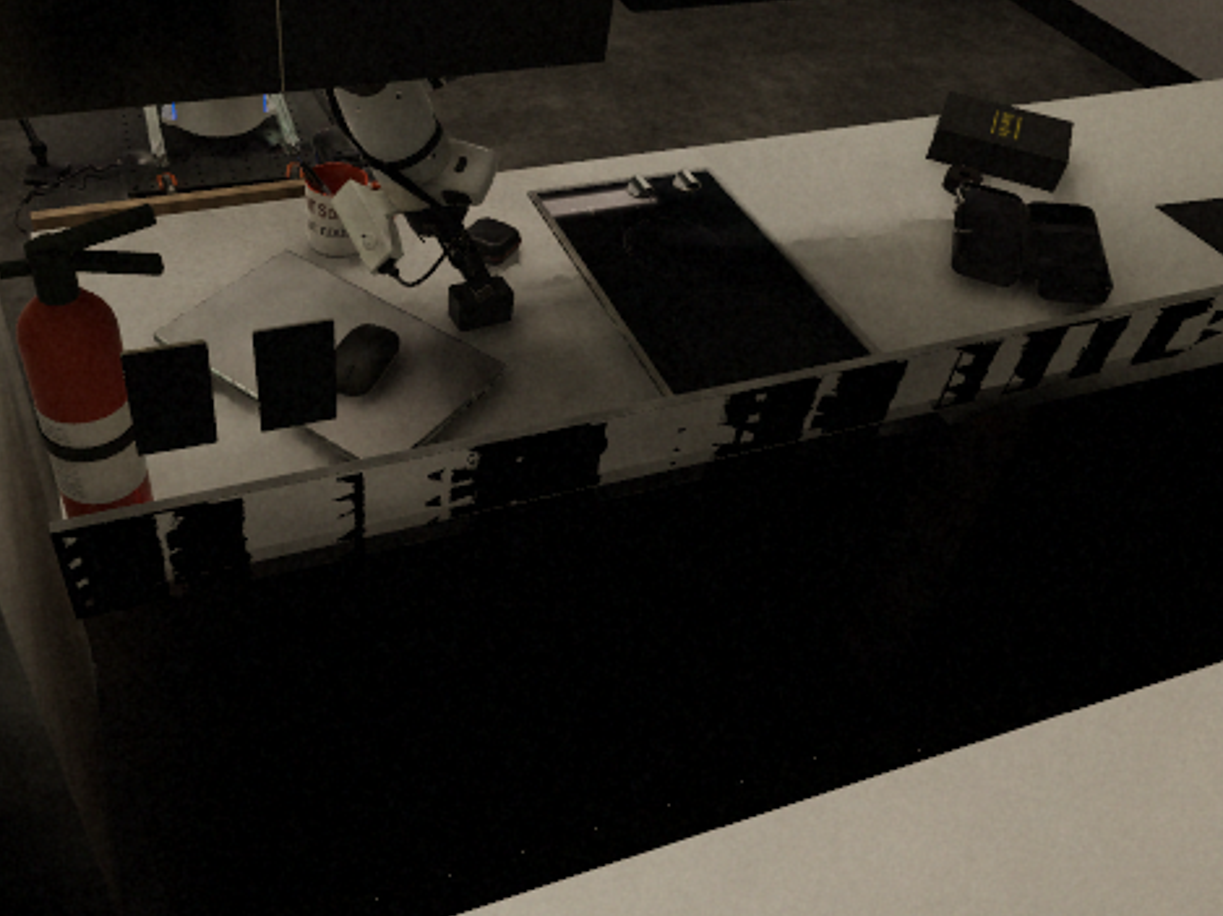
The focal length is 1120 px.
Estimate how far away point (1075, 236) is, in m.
1.651
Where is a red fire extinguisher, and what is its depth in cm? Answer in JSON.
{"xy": [97, 429], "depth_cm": 98.1}
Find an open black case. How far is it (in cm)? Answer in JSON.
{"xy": [1075, 254], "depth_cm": 161.7}
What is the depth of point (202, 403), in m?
0.957
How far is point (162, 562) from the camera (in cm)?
107.6
